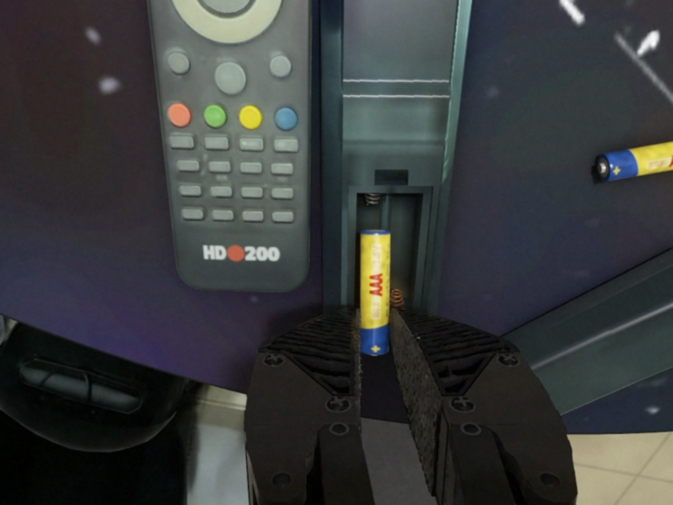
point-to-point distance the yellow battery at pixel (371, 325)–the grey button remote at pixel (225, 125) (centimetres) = 8.2
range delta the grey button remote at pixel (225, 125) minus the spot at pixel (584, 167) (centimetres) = -3.2
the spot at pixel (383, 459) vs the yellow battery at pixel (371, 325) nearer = yellow battery at pixel (371, 325)
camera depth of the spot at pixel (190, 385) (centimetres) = 116.3
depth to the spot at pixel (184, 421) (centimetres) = 113.5
